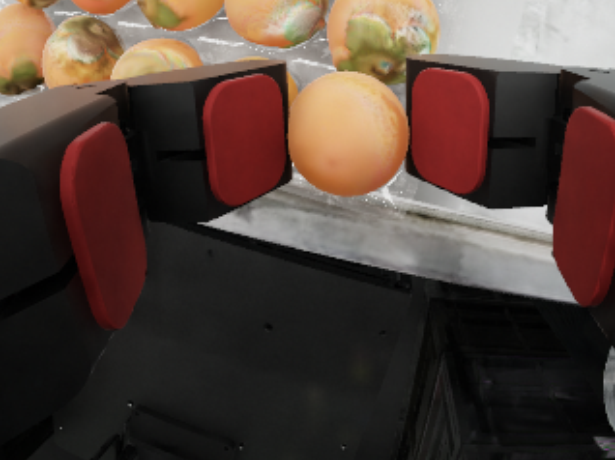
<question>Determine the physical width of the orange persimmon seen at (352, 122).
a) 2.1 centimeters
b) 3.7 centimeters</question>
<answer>b)</answer>
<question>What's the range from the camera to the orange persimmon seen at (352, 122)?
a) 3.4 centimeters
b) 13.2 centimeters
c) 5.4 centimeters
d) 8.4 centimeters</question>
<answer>b)</answer>
